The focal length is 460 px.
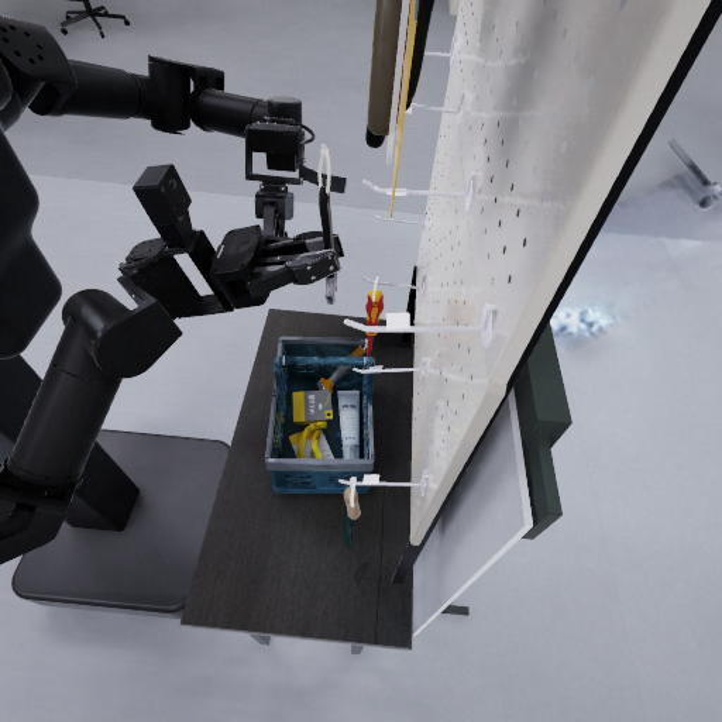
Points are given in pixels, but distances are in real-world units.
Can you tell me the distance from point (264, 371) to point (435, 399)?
66.6cm

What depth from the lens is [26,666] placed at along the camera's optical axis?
4.734ft

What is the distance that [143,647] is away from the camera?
148.7cm

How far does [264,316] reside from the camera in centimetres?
237.3

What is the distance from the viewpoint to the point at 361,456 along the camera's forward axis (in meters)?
0.995

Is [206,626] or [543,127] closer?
[543,127]

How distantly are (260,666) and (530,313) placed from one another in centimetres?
163.0

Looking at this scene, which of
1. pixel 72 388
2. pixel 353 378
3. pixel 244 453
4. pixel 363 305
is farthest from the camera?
pixel 363 305

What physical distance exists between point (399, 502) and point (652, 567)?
4.460 ft

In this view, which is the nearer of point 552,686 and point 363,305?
point 552,686

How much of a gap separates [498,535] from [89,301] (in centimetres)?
48.8

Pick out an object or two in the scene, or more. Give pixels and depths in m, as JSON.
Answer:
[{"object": "garden trowel", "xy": [354, 512], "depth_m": 0.624}, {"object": "adjustable wrench", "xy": [326, 198], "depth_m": 0.444}]

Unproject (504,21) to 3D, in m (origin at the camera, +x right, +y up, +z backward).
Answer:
(0.115, 0.273, -0.368)

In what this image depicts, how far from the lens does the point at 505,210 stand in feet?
1.039

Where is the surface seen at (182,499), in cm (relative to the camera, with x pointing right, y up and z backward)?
(-61.0, -47.5, -156.7)

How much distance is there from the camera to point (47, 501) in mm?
492

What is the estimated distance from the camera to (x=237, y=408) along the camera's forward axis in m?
2.039

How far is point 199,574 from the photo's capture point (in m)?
0.845
